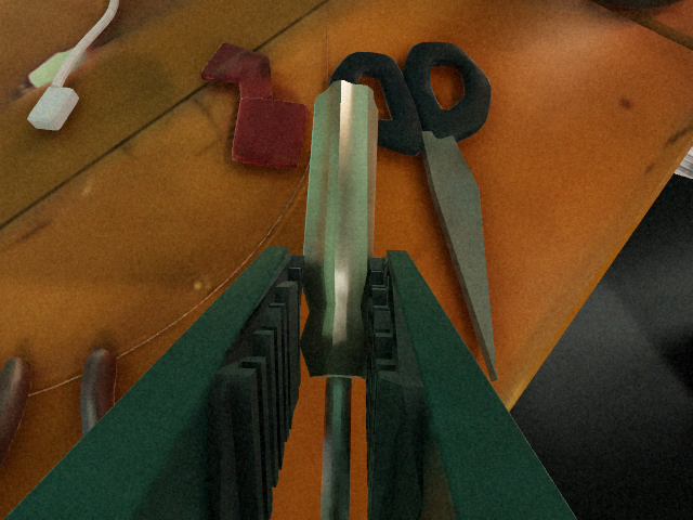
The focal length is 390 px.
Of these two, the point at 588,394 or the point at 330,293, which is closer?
the point at 330,293

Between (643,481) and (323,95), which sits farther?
(643,481)

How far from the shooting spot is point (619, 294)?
423 mm

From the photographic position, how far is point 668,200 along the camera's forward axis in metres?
0.47

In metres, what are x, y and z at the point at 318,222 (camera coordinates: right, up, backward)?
(-0.005, 0.007, -0.078)

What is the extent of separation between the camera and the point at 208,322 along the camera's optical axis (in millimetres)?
47

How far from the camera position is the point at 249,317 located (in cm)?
4.9

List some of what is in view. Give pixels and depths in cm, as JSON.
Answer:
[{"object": "screwdriver", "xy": [344, 288], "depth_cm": 7.1}, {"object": "white usb cable", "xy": [63, 104], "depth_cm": 16.3}, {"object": "red tag", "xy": [275, 143], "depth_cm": 15.6}, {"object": "black handled scissors", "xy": [421, 114], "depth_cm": 16.1}]

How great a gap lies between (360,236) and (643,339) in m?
0.45

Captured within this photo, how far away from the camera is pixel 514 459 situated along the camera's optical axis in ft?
0.09

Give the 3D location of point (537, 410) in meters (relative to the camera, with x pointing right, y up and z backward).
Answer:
(0.182, -0.143, -0.376)

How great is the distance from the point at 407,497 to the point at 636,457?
44.3 centimetres

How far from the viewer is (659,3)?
19.1 cm

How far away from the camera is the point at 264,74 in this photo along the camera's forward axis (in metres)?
0.17

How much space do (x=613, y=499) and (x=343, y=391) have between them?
0.41 metres

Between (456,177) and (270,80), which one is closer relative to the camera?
(456,177)

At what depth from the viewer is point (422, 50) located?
0.574 feet
